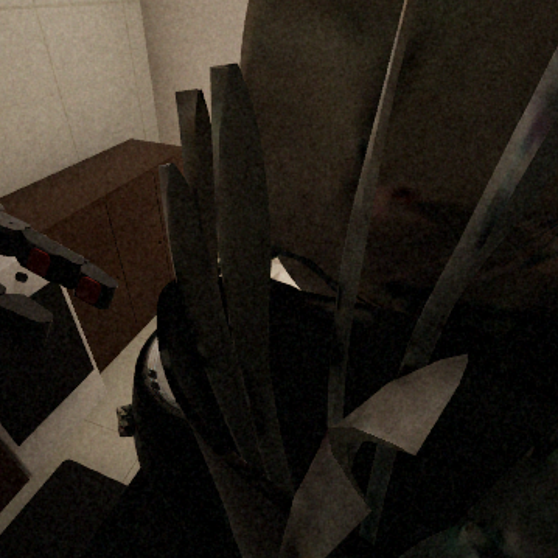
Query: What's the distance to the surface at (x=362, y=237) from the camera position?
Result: Approx. 3.5 in
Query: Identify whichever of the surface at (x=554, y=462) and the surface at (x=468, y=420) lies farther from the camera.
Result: The surface at (x=468, y=420)
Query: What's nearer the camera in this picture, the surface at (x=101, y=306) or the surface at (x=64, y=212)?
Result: The surface at (x=101, y=306)
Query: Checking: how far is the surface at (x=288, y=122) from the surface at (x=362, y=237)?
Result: Approx. 2.9 in
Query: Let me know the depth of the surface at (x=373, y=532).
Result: Approx. 4.8 in
